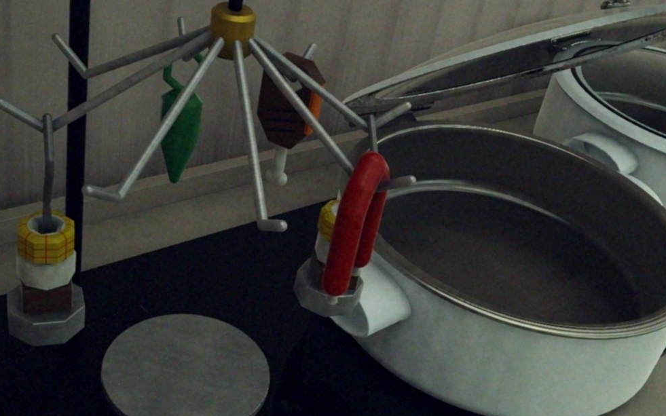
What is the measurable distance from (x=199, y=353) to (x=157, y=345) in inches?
1.09

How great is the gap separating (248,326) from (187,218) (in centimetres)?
16.8

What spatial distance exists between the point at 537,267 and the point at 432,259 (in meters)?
0.106

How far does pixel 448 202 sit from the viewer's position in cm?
89.0

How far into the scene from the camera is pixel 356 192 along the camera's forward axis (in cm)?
40.9

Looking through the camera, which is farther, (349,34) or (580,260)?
(349,34)

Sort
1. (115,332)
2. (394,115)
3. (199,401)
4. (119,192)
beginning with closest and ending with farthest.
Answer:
(119,192) < (394,115) < (199,401) < (115,332)

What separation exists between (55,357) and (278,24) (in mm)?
414

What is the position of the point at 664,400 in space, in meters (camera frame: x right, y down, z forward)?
(0.296, 0.172, 0.759)

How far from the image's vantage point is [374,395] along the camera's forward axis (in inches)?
27.25

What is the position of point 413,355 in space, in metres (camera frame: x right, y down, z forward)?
(0.064, 0.118, 0.681)

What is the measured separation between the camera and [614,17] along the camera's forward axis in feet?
1.811

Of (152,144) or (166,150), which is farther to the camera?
(166,150)

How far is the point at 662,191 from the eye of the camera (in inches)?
37.69

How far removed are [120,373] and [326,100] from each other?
0.218 meters

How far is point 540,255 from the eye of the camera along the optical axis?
33.07 inches

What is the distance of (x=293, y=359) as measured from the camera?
0.709 meters

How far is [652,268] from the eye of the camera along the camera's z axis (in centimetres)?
80.6

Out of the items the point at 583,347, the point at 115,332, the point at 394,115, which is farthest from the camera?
the point at 115,332

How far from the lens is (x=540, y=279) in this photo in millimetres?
806

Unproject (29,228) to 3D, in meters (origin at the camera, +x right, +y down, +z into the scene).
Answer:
(-0.157, 0.011, 0.442)

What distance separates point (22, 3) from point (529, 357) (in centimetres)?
49.4
